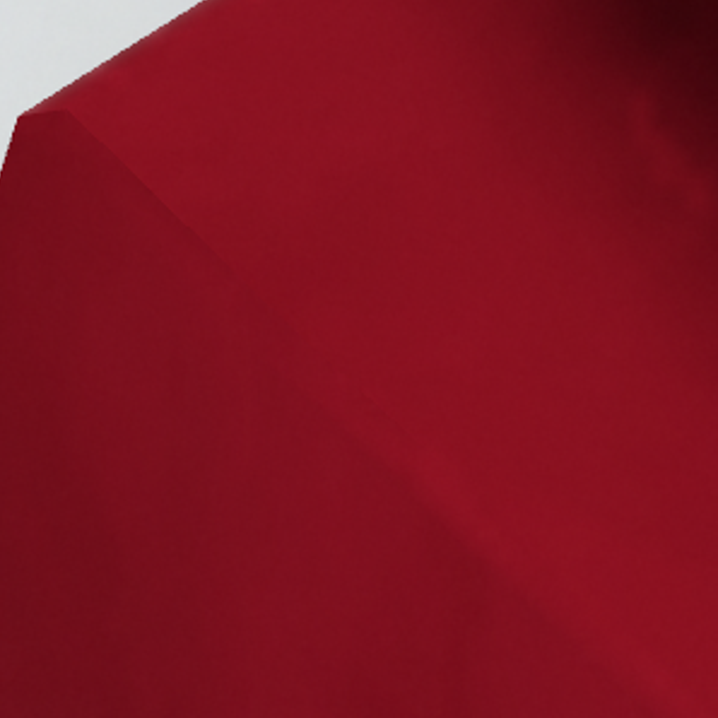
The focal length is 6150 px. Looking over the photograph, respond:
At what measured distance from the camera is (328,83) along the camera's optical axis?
2.227ft

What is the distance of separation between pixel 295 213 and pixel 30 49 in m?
0.13

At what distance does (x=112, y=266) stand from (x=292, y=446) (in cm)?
3.2

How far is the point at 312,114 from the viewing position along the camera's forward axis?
67.6 centimetres

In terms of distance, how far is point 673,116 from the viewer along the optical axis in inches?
26.65

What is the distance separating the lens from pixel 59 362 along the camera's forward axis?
67.9 cm

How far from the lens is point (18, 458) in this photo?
2.245ft

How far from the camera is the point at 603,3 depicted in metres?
0.69

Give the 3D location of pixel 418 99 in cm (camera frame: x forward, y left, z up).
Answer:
(67.8, -0.7, 2.9)

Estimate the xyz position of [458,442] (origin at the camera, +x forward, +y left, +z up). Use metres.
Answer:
(0.644, -0.010, -0.009)

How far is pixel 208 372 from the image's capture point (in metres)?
0.66

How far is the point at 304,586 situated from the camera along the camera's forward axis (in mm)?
655

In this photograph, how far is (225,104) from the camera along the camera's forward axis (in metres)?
0.68

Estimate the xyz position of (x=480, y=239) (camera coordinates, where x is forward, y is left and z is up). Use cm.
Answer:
(66.4, -1.3, 1.3)

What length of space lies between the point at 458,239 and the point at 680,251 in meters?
0.02
